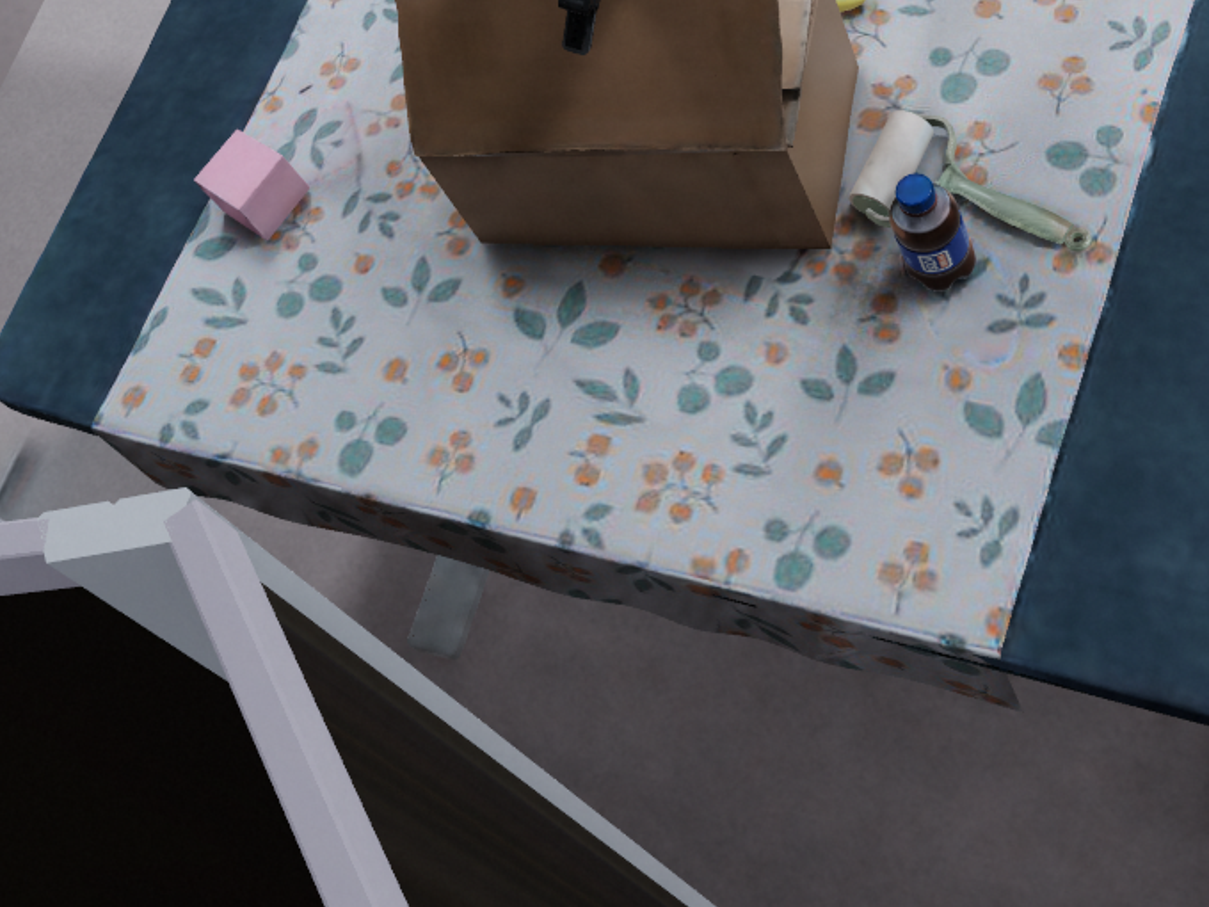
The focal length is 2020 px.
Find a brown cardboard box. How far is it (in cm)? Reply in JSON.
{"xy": [676, 73], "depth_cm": 165.2}
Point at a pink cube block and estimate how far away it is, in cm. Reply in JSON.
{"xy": [239, 168], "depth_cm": 196.3}
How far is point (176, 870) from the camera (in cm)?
103.4
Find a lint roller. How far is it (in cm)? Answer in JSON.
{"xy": [880, 166], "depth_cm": 175.3}
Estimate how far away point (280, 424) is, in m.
1.87
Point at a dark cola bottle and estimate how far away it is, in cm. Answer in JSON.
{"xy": [925, 248], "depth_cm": 165.1}
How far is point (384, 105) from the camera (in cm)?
202.6
